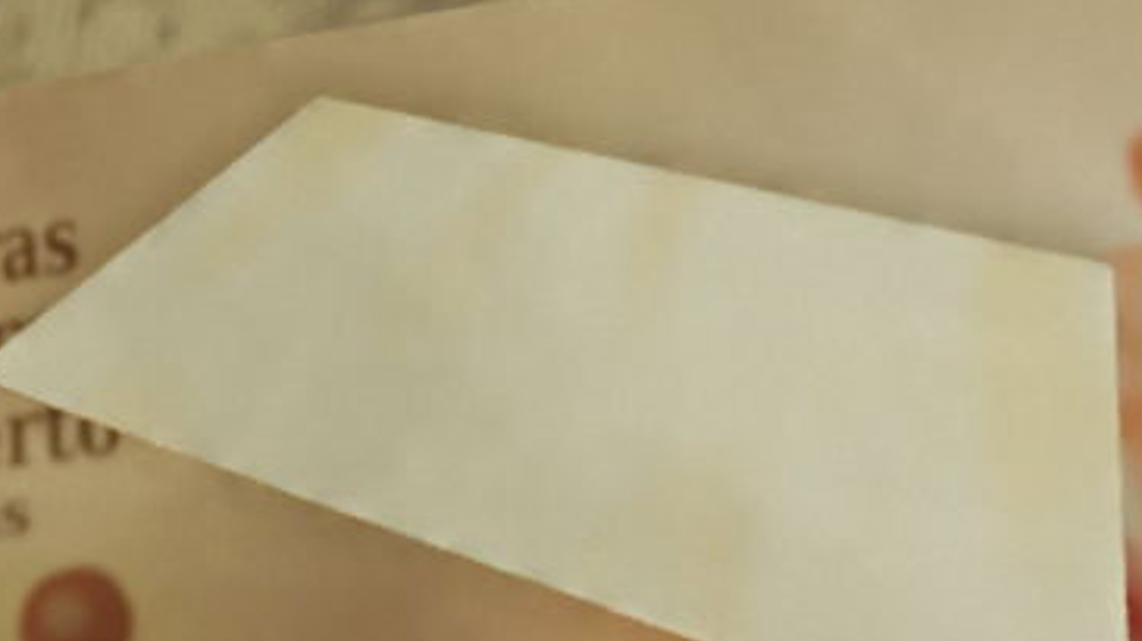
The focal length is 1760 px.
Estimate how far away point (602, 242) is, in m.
0.219
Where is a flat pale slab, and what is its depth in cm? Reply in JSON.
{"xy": [680, 411], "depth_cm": 21.1}
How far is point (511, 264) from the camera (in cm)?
22.2
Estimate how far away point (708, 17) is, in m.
0.225
